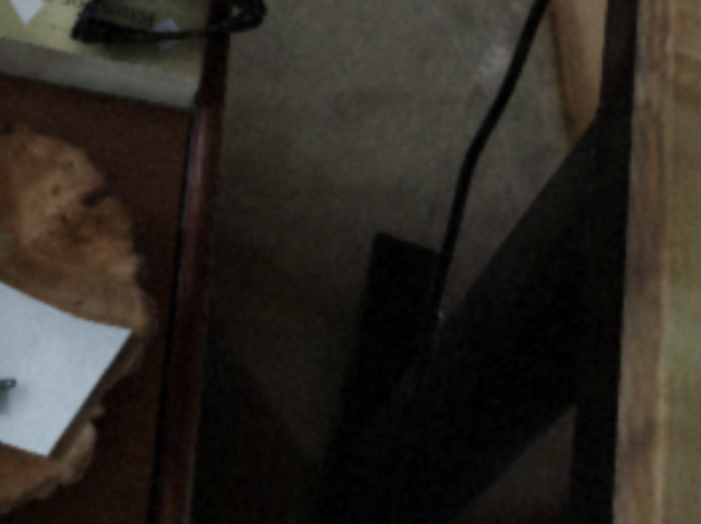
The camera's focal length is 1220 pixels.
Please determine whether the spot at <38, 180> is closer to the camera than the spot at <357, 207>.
Yes.
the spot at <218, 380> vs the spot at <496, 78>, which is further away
spot at <496, 78>
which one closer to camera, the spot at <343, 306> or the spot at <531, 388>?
spot at <531, 388>
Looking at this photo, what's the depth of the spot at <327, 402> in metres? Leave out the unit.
1.180
